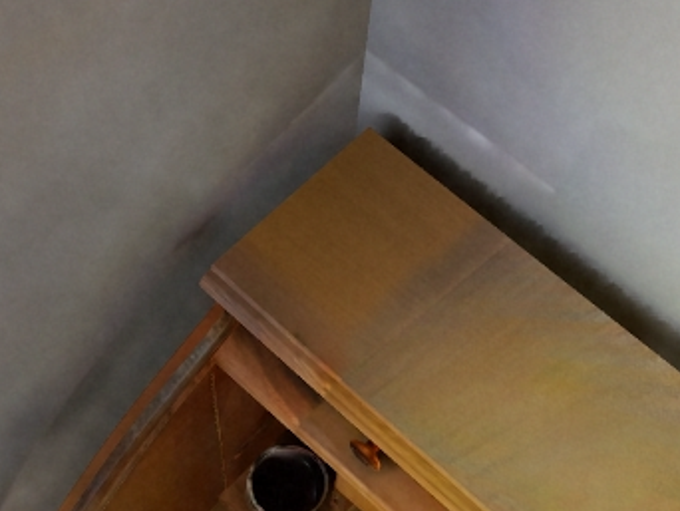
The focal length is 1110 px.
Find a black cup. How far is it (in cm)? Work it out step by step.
Pixel: (273, 482)
Endpoints: (250, 470), (316, 510)
Size in pixels = sqrt((316 - 250)**2 + (510 - 470)**2) = 77 px
Real size ~ 7.8 cm
Distance = focal length * real size / size in pixels = 1110 * 7.8 / 77 = 112.4 cm
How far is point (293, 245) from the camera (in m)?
0.885
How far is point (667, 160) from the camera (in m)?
0.769
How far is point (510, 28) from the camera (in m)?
0.794
